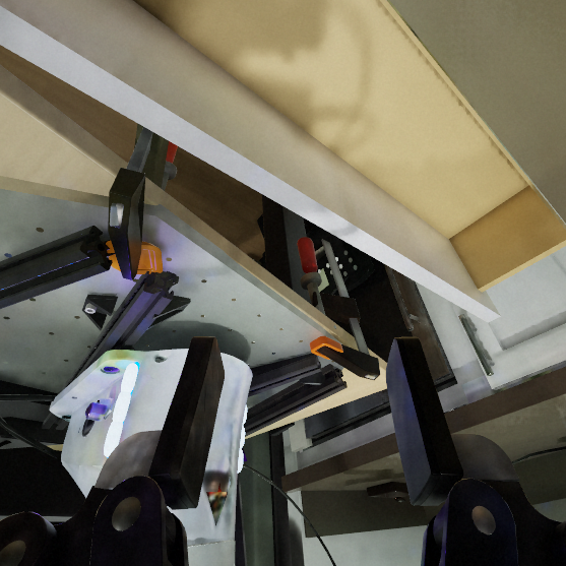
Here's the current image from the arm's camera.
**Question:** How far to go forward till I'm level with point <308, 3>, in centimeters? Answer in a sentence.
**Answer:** Counting only the direction the gripper points, point <308, 3> is ahead of the jaw tips by 26.5 centimetres.

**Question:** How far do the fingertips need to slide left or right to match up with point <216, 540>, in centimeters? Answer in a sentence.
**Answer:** The left-right offset of point <216, 540> with respect to the end effector is 6.8 centimetres to the left.

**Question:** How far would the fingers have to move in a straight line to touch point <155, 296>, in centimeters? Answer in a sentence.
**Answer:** From the end effector fingertips to point <155, 296> it is 21.8 centimetres.

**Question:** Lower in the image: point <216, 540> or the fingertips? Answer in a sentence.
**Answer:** In the image, point <216, 540> appears lower than the fingertips.

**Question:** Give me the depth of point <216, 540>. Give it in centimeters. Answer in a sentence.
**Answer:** The scene depth at point <216, 540> is 26.1 centimetres.

